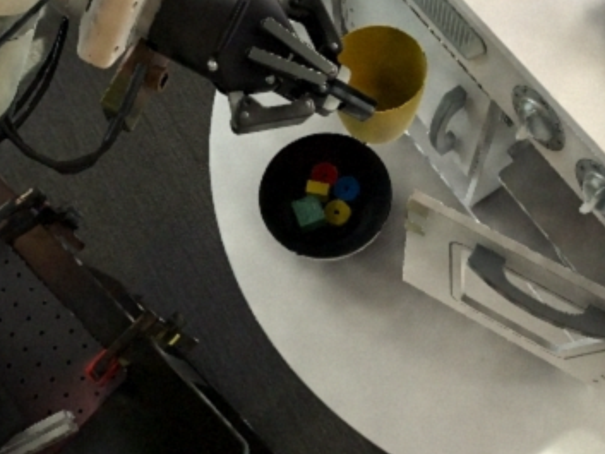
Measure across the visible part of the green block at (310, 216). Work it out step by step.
Actual span: about 4.6 cm
Opposite edges: (303, 197), (315, 229)
Span in pixels = sqrt((315 - 303)^2 + (229 - 197)^2) = 34 px
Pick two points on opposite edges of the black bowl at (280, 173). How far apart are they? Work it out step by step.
Actual span: about 17.1 cm
Opposite edges: (279, 242), (371, 149)
Span in pixels = sqrt((371 - 279)^2 + (242 - 149)^2) = 131 px
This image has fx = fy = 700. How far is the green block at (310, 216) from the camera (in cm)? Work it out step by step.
Depth = focal length * actual span / span in pixels = 700 * 4.6 / 34 = 94.7 cm
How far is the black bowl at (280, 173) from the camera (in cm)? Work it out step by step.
Depth = focal length * actual span / span in pixels = 700 * 17.1 / 131 = 91.4 cm
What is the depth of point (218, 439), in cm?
77.0
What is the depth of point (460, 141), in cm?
71.7
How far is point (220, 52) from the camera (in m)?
0.498
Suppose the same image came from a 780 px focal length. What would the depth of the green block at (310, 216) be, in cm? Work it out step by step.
Depth = focal length * actual span / span in pixels = 780 * 4.6 / 34 = 105.5 cm
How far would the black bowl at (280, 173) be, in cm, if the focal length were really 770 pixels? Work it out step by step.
Depth = focal length * actual span / span in pixels = 770 * 17.1 / 131 = 100.5 cm
